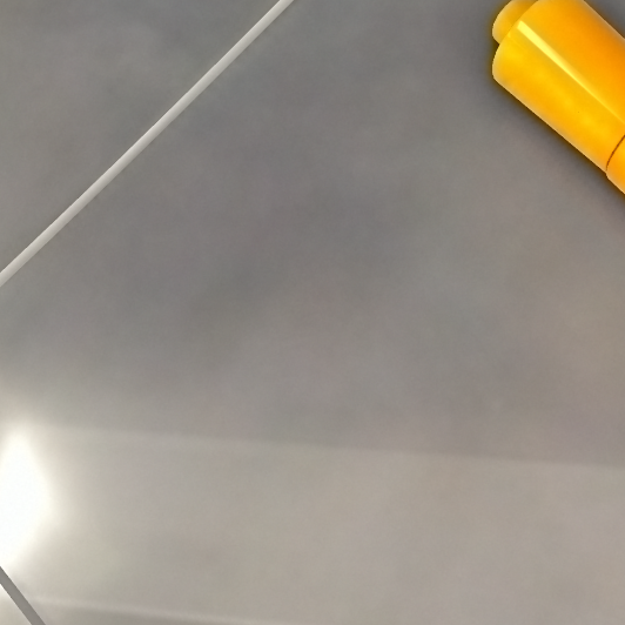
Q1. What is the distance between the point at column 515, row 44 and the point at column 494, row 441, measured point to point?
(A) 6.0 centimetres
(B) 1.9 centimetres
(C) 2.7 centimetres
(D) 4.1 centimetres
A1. A

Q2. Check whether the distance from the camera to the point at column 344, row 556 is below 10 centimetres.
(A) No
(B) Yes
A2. A

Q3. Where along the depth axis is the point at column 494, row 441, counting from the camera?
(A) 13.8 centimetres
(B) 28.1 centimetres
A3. A

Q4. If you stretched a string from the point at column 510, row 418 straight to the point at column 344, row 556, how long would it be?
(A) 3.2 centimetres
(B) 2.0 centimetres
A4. A

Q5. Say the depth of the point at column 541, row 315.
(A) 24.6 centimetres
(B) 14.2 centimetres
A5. B

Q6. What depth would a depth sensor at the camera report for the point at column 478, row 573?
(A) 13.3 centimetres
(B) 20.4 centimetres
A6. A

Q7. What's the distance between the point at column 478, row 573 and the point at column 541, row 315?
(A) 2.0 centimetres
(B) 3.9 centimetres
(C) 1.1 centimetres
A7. B

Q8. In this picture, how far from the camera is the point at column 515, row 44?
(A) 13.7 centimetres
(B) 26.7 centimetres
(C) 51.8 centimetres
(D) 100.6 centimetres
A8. A

